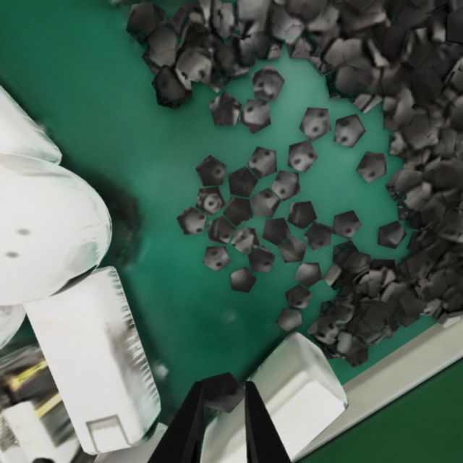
For the fingertips to be even with the dark grey chunk near (141, 22), the arm must advance 54 mm.
Relative to the gripper, the dark grey chunk near (141, 22) is on the left.
In the wrist camera image, pointing straight at the dark grey chunk near (141, 22) requires the gripper to move up.
